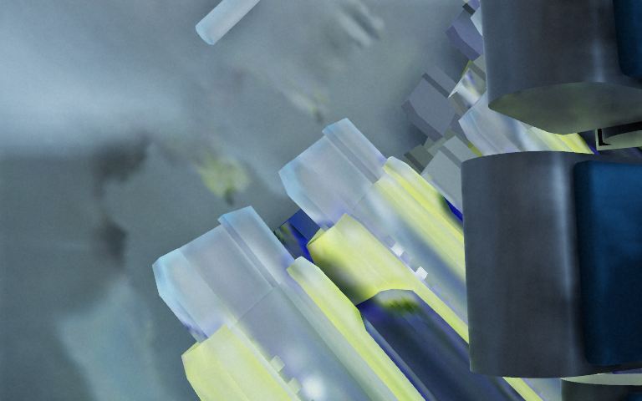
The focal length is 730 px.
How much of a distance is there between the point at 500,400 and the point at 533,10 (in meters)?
0.074

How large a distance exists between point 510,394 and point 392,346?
21mm

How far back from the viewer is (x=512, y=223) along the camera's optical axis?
0.259 ft

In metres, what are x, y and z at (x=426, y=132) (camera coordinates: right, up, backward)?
(0.028, 0.018, -0.192)

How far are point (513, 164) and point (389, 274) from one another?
0.155 feet

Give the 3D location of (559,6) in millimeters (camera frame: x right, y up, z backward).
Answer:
(23, 19, -72)

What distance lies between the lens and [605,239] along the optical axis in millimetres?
78

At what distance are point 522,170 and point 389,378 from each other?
45 mm

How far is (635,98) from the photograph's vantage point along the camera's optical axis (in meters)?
0.080

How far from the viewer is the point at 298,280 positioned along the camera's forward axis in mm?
111

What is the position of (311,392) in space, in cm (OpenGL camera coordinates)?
(-0.1, -2.8, -10.8)

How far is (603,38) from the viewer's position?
0.236ft

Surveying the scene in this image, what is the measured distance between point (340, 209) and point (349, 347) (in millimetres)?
25

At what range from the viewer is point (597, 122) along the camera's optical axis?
0.306ft

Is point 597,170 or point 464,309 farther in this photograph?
point 464,309

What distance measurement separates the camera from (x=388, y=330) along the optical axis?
0.413ft

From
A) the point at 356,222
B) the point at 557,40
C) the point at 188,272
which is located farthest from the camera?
the point at 356,222

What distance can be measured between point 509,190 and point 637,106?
19mm

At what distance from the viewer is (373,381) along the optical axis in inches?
4.35

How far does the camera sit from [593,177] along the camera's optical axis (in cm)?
7.8

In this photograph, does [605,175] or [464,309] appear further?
[464,309]

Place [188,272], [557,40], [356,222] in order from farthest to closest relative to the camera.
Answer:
[356,222], [188,272], [557,40]

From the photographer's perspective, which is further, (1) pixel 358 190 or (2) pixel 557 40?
(1) pixel 358 190
